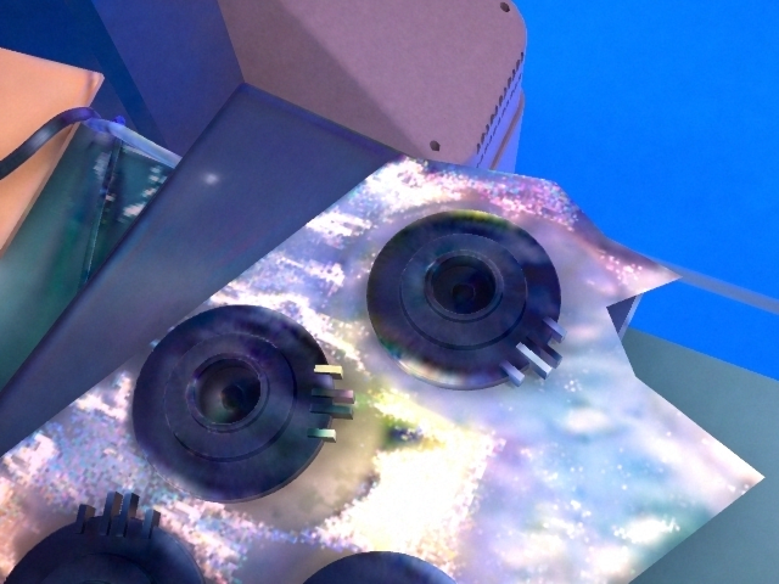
The breadth of the dark disc at (273, 394) is about 2.1 inches.
In camera coordinates, the dark cable at (16, 159) has a depth of 12.4 inches.
The dark disc at (273, 394) appears at a camera distance of 8.5 inches.
